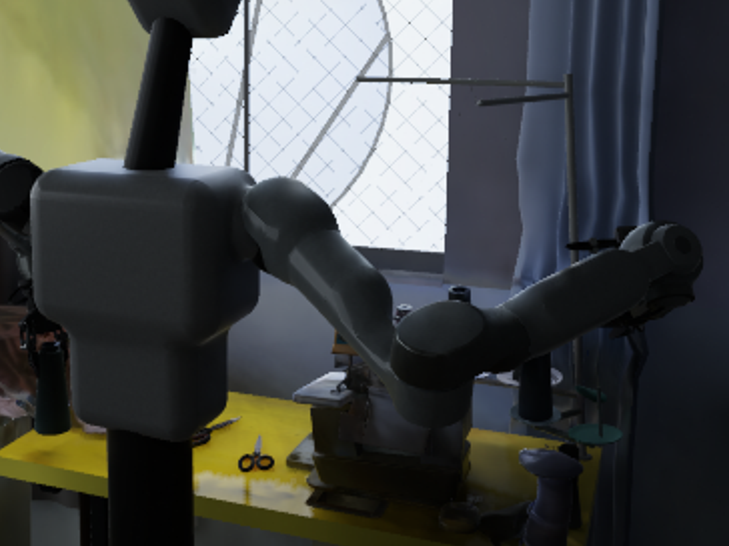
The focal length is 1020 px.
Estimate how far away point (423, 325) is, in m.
1.098
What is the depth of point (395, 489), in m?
1.798
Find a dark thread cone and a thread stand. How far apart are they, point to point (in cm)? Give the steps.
Dark thread cone: at (51, 415), depth ≈ 197.9 cm
Thread stand: at (373, 79), depth ≈ 206.2 cm
Gap across the image ≈ 91.9 cm
Depth gap = 206.2 − 197.9 = 8.3 cm
Straight-line distance = √(gap across the image² + depth gap²) = √(91.9² + 8.3²) = 92.3 cm
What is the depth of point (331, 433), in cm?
184.5
